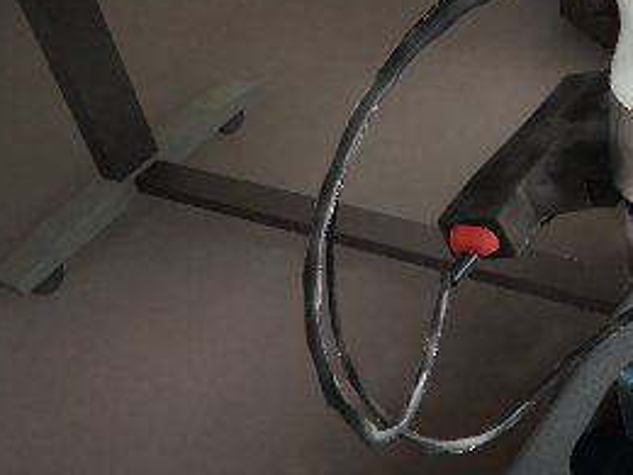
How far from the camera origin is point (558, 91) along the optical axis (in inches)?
18.81

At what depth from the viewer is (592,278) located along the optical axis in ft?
4.269

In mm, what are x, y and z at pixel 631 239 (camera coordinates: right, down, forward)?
(144, 1, 417)

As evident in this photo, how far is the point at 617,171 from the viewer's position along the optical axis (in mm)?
393

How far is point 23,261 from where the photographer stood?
1673mm

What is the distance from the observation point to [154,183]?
1754 mm

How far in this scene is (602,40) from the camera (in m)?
1.956

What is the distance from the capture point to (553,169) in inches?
16.30

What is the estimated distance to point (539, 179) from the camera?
41.0 centimetres

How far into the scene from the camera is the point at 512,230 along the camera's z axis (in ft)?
1.318
